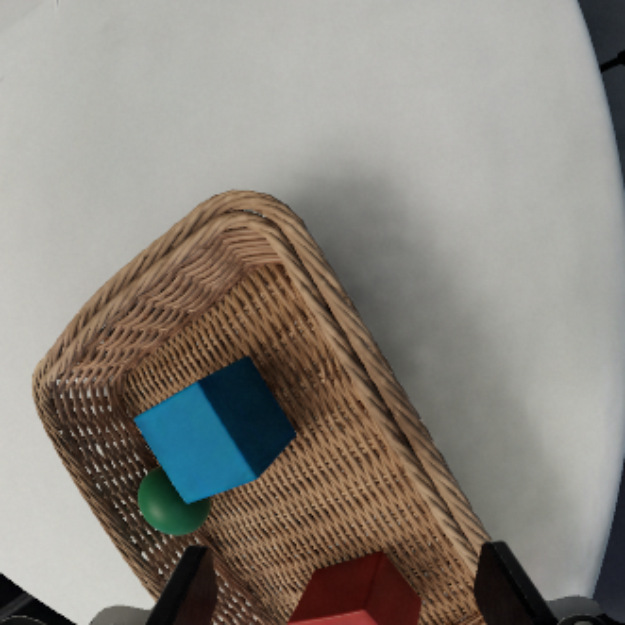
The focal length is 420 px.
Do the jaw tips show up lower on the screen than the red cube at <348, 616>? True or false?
False.

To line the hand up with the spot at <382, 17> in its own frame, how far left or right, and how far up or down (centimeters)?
Go 2.2 cm to the right and 21.7 cm up.

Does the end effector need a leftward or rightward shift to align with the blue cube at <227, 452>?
Left, I think.

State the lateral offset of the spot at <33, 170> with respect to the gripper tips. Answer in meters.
Best guess: 0.243 m to the left.

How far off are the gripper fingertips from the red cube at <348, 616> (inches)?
I estimate 4.0 in.

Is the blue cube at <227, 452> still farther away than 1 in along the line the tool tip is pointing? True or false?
True.

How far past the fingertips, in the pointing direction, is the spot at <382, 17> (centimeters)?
Looks like 8.7 cm.

